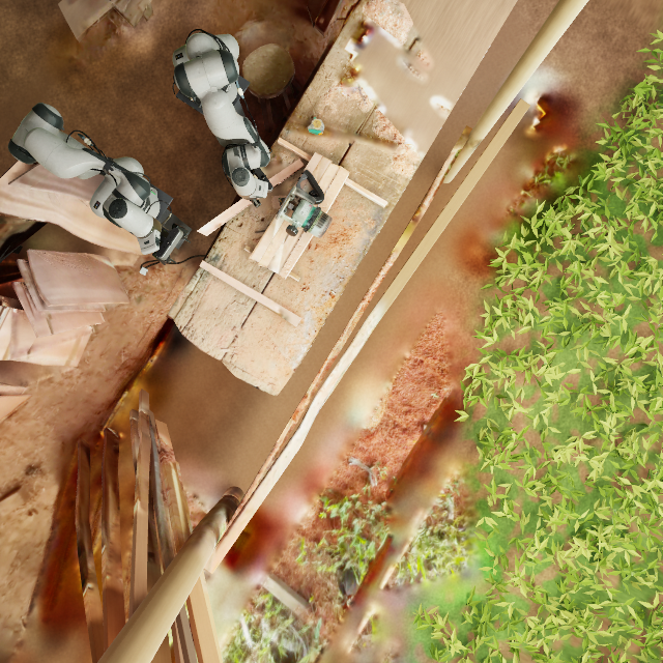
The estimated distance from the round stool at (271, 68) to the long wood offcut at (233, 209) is 0.7 m.
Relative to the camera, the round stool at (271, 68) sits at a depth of 2.9 m.
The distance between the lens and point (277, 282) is 2.7 m.
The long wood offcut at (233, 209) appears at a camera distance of 2.7 m.
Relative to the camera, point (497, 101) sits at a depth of 2.3 m.
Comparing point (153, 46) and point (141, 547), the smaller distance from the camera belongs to point (141, 547).
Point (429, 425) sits 3.3 m from the camera.
